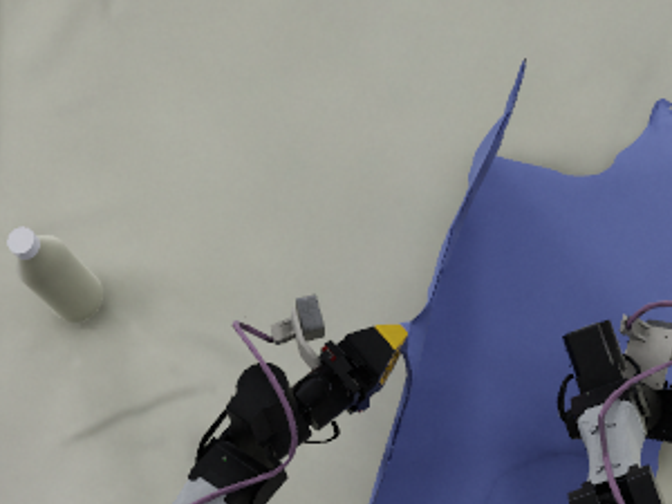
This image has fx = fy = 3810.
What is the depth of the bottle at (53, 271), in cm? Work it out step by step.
Real size: about 6.6 cm
Endpoints: (33, 292), (72, 253)
Size in the image = sqrt((72 - 33)^2 + (292 - 253)^2) = 55 px
Depth = focal length * real size / size in the image = 3810 * 6.6 / 55 = 457.2 cm
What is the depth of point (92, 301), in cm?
464.7
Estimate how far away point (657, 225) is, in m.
4.470
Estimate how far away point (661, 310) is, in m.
4.435
